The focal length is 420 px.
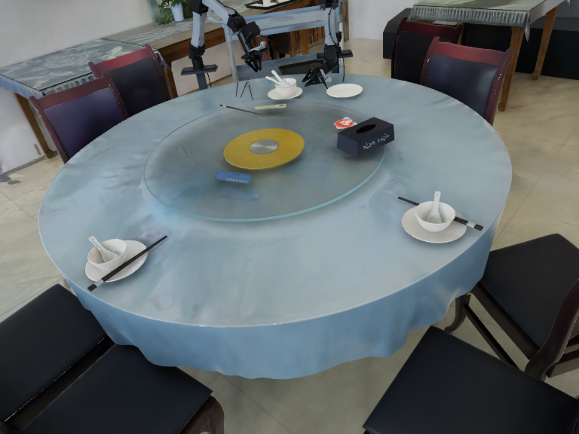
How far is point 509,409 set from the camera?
1.103m

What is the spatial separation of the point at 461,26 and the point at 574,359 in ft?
6.402

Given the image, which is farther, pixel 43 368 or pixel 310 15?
pixel 310 15

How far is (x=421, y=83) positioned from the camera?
2.400 metres

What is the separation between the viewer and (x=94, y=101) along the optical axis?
2.393 m

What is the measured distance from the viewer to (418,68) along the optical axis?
8.844 feet

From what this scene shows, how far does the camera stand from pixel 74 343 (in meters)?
1.447

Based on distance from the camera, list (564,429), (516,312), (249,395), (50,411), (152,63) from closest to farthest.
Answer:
(564,429), (50,411), (516,312), (249,395), (152,63)

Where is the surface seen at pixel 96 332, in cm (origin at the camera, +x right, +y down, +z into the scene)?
(-67.1, 40.3, 148.0)

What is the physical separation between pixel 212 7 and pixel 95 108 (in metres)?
0.868

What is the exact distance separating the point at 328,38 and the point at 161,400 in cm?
182.2

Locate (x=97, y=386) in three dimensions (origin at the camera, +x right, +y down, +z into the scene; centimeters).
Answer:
(-58.6, 51.6, 129.5)

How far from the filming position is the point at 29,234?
280.0 cm

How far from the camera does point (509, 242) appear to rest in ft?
7.402

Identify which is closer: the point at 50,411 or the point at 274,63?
the point at 50,411

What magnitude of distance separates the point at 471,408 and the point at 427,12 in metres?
3.244

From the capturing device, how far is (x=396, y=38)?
276.5 cm

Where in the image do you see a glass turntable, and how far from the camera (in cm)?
(225,151), 173.7 cm
